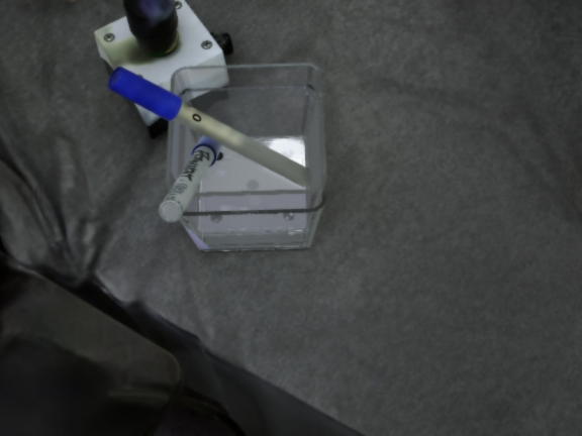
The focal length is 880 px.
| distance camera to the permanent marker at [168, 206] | 48.8 centimetres |
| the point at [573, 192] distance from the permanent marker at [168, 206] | 32.1 centimetres |
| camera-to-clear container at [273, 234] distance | 59.9 centimetres |
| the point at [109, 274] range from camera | 62.6 centimetres |
